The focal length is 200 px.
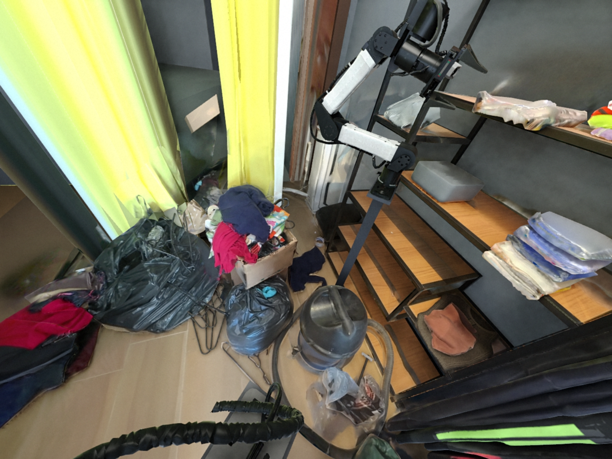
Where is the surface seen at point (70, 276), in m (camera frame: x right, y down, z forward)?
(-1.224, 0.242, 1.048)

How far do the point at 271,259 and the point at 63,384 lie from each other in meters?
1.075

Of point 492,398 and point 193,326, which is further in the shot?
point 193,326

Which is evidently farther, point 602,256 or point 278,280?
point 278,280

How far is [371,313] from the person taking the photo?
134.7 cm

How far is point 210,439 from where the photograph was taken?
0.122 meters

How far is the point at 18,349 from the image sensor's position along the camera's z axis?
2.647 feet

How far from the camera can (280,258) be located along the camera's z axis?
3.476ft

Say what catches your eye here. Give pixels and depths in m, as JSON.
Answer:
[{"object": "pale clothes pack", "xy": [528, 110], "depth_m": 0.441}, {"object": "grey block", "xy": [448, 183], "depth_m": 0.687}, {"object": "black bag", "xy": [151, 283], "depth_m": 0.988}, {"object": "vacuum cleaner", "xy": [329, 324], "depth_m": 0.820}]

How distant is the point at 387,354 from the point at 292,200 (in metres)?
1.611

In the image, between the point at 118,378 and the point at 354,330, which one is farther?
the point at 118,378

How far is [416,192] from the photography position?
78.7cm

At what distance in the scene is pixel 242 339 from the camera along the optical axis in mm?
1014

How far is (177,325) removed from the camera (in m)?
1.152

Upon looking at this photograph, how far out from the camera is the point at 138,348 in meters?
1.046

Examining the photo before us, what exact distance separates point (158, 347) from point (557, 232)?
1.577m

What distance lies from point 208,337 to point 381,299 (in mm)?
976

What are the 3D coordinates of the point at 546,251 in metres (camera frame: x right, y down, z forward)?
(0.525, 0.047, 0.440)
